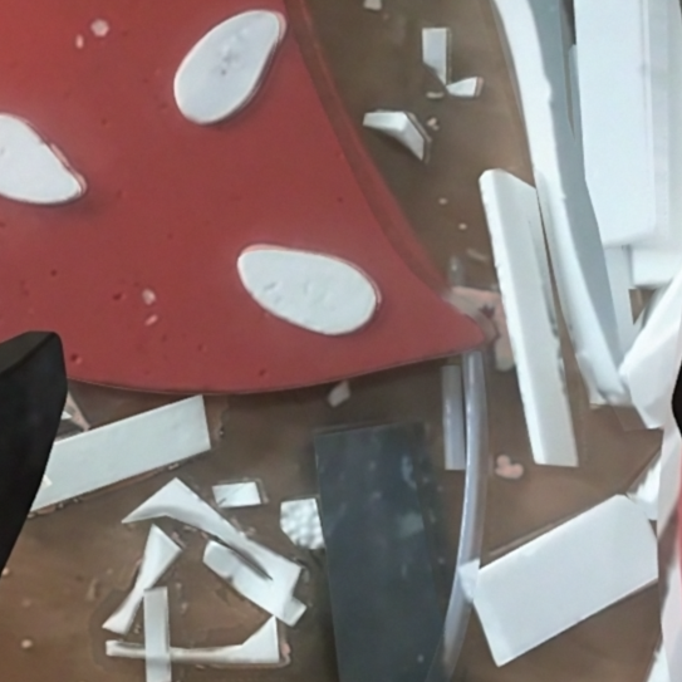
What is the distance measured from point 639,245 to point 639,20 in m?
0.102

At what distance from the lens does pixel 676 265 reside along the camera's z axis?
34.4cm

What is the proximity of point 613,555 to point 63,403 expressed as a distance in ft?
0.927

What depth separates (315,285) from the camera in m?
0.327

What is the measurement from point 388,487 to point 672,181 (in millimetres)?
187

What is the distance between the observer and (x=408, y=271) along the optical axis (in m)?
0.335

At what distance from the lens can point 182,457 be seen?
1.066 ft

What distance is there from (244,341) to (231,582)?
0.099 meters

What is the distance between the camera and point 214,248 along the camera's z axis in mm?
329

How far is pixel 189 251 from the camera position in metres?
0.328

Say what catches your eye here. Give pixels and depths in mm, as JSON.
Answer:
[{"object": "dark rectangular slab", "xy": [388, 662], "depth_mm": 315}, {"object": "short white bar", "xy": [108, 462], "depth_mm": 320}, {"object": "red mushroom cap", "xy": [15, 78], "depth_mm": 331}, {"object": "white strip", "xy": [609, 78], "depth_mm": 352}]

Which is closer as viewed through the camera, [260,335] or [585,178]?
[260,335]

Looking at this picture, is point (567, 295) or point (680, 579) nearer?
point (680, 579)

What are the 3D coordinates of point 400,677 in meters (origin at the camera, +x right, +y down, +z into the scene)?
(0.024, 0.135, 0.314)

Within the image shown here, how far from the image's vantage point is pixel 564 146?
34.6cm

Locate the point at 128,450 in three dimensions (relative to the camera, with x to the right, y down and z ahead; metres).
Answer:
(-0.089, 0.046, 0.321)

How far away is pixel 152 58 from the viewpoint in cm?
33.7

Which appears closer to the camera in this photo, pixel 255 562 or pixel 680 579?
pixel 680 579
